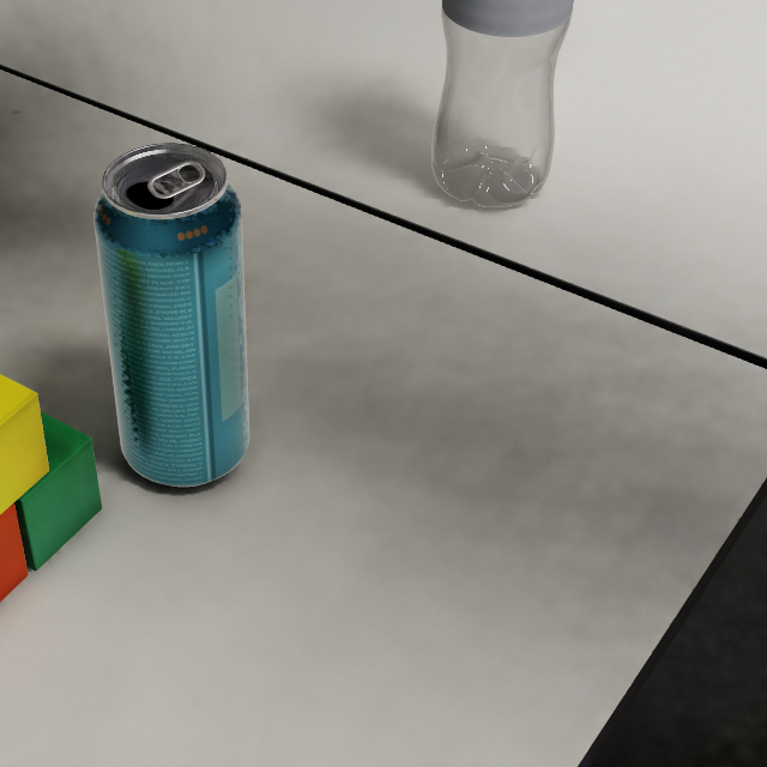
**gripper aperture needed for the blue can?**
2.5in.

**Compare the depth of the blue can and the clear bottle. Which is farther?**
The clear bottle.

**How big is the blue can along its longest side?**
6.6in.

